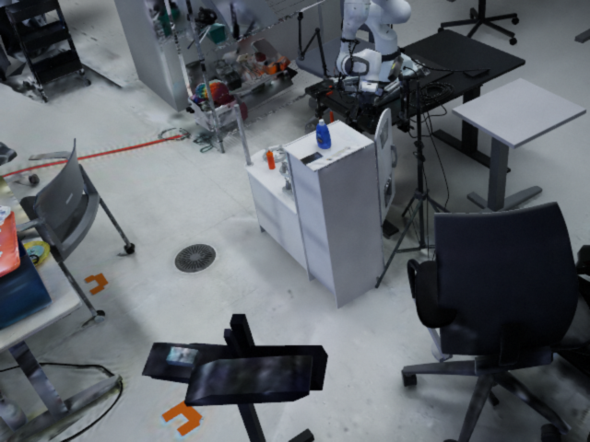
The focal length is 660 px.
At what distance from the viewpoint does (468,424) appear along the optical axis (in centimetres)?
248.4

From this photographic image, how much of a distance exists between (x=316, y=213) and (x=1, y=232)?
129.6 centimetres

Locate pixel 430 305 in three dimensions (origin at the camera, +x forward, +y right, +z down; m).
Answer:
(2.147, 0.444, 0.275)

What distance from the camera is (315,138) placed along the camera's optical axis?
9.348 ft

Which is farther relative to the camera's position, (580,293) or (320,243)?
(320,243)

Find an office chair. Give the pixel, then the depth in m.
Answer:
(501, 318), 2.136 m

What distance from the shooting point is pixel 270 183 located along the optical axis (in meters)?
3.29

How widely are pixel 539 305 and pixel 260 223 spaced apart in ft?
6.02

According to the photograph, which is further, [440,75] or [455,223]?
[440,75]

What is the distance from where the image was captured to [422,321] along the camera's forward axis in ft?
6.91

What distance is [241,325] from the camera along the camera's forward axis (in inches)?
77.20

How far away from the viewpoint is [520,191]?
3621 mm

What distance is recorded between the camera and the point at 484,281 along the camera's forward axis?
2030 mm

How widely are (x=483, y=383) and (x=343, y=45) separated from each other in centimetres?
155.3

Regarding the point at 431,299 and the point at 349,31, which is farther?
the point at 349,31

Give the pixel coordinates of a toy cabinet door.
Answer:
(385, 180)

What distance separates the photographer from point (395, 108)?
319.8cm

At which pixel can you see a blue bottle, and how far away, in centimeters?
(322, 142), 274.8 centimeters

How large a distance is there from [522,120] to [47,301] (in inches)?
88.43

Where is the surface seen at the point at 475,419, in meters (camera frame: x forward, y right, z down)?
(2.489, 0.682, 0.752)
